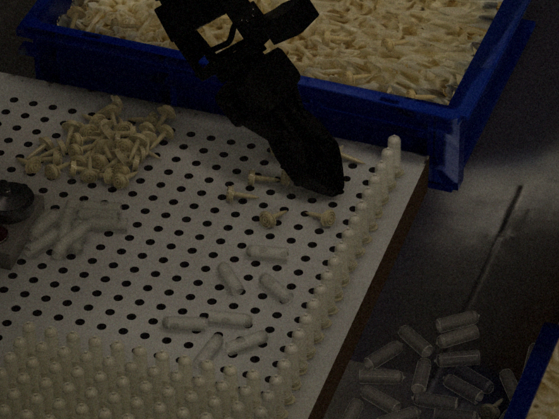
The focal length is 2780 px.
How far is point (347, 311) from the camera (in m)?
2.96
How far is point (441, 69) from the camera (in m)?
3.25
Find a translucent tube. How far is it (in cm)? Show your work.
Pixel: (450, 357)
Opposite edges: (433, 360), (479, 357)
Apparent span = √((479 − 433)² + (360 − 357)²) = 46 px
Real span ≈ 4.9 cm
Depth = focal length × real span / apparent span = 2780 × 4.9 / 46 = 296.1 cm
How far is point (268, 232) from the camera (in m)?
3.06
